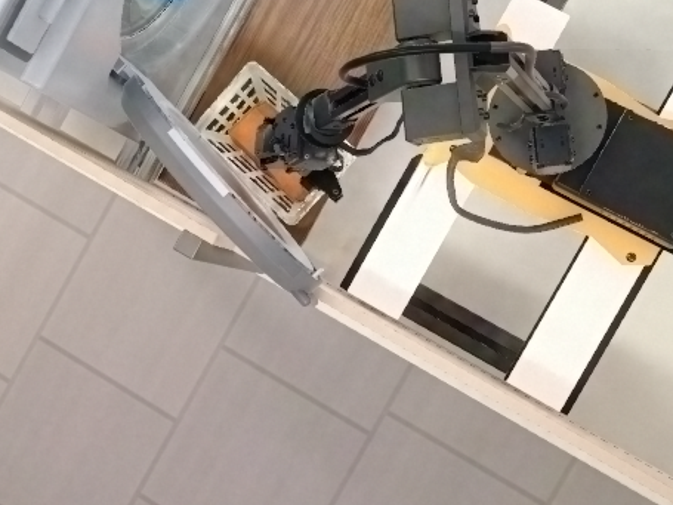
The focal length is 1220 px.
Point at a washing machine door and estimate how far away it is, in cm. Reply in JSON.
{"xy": [250, 236], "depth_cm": 96.7}
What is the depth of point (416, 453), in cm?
208.3
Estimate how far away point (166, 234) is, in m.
2.207
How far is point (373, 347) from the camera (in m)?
2.112
